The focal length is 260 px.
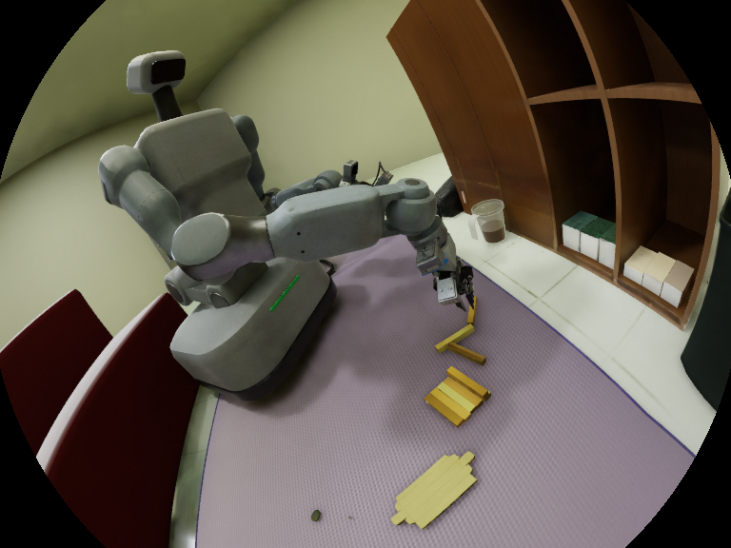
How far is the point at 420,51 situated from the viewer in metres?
0.675

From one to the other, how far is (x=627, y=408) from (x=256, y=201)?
96.0 centimetres

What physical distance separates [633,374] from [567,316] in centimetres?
21.9

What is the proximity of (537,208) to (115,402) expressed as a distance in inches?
55.41

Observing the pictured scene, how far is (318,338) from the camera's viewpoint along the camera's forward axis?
86.4 cm

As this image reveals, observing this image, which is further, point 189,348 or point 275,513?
point 189,348

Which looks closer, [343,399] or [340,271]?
[343,399]

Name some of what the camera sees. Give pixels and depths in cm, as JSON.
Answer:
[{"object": "cream white box", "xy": [655, 285], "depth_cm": 31.3}]

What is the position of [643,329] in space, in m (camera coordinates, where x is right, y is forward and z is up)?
(0.589, 0.312, -0.118)

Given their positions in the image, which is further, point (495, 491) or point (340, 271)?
point (340, 271)

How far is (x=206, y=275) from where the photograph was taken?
13.07 inches

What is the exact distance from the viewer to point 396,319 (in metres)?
0.765

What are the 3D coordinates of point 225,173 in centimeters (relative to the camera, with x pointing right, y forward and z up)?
(-35.4, 55.6, 25.3)

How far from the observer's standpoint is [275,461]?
1.614ft

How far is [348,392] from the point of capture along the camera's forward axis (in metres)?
0.606

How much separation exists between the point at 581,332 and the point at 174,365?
1344 millimetres

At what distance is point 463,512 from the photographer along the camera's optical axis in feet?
0.876

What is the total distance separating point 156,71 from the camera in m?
0.356
